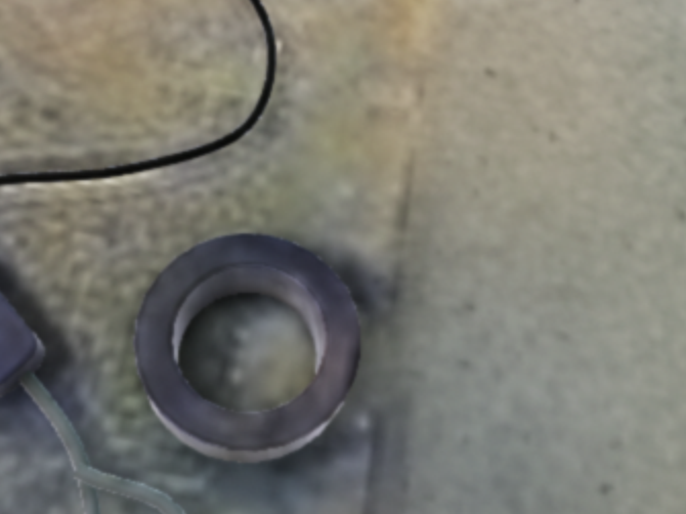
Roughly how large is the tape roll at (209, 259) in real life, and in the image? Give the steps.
True size ≈ 12.3 cm
Edges: (246, 233), (246, 462)
Size in pixels = 462 - 233 = 229 px
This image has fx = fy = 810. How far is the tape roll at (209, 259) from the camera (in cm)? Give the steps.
Depth = focal length · true size / size in pixels = 810 · 12.3 / 229 = 43.5 cm
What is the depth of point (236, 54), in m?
0.54
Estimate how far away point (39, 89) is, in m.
0.51
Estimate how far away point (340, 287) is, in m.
0.44
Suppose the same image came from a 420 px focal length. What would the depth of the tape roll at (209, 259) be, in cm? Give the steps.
Depth = focal length · true size / size in pixels = 420 · 12.3 / 229 = 22.6 cm
